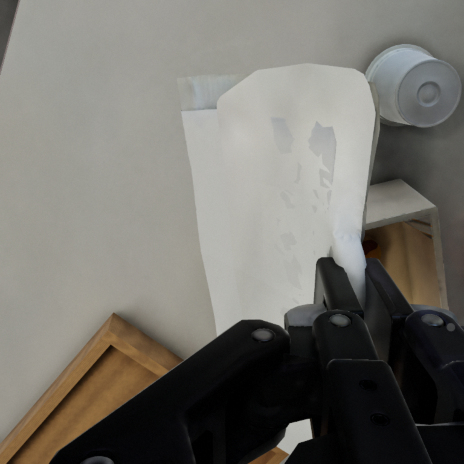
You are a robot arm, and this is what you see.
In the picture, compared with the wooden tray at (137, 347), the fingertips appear higher.
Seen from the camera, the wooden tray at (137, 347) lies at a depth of 15 in.
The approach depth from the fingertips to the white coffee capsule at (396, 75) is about 6 in.
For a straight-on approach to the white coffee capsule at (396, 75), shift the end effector 2 in to the right and 2 in up.
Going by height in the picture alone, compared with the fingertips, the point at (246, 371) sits lower.
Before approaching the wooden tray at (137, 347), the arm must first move 4 in to the left and 5 in down.
